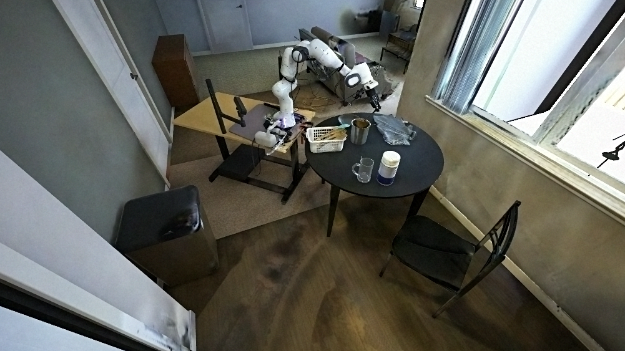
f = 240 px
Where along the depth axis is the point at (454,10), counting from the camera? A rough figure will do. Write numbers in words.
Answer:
one hundred eighty-one centimetres
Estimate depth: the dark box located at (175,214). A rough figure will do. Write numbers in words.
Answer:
one hundred forty-eight centimetres
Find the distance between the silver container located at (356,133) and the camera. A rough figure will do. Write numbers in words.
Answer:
one hundred eighty-three centimetres
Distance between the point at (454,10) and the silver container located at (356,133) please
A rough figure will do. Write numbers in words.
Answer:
one hundred twenty centimetres
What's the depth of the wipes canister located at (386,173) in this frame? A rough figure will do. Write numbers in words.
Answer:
one hundred fifty-one centimetres
